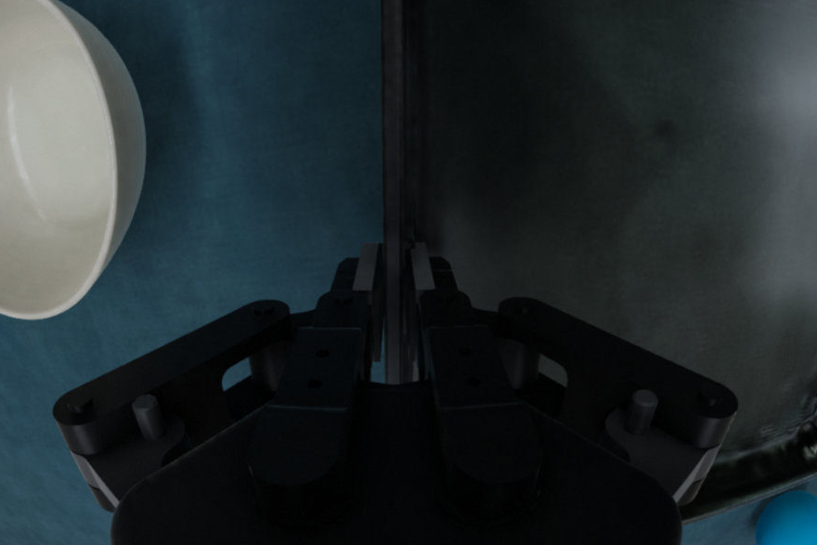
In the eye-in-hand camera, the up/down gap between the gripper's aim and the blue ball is 22.6 cm down.
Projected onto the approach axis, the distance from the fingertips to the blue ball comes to 0.6 cm.
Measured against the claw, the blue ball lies right.
